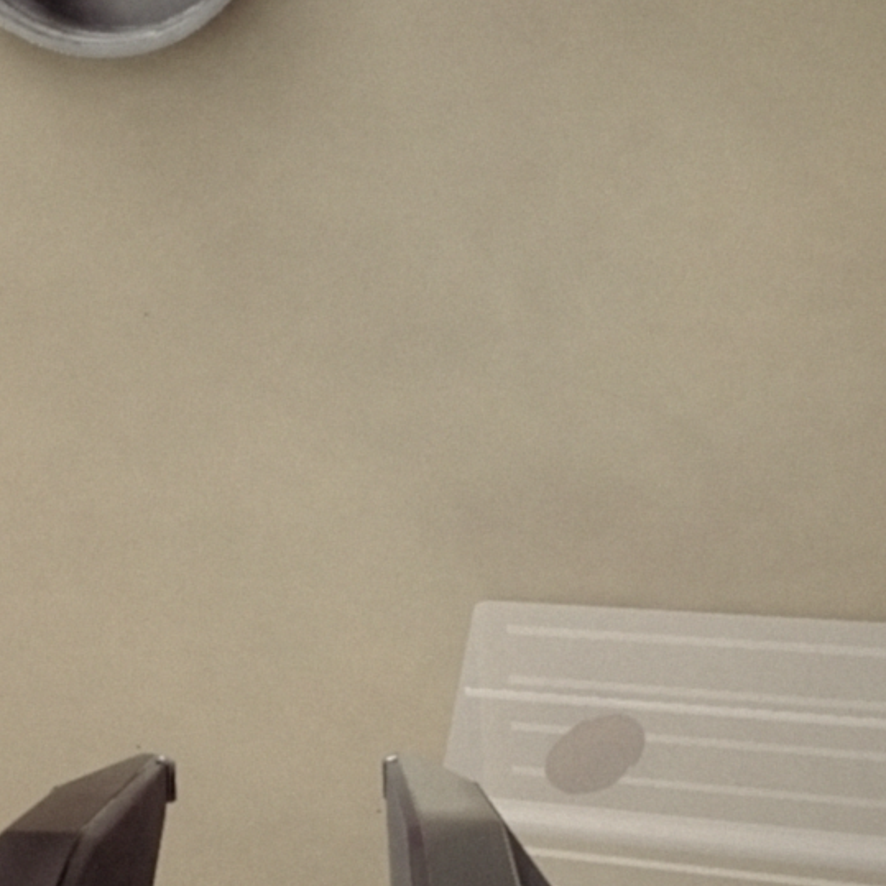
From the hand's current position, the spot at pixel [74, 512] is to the left.
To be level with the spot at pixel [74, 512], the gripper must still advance 8.4 centimeters.
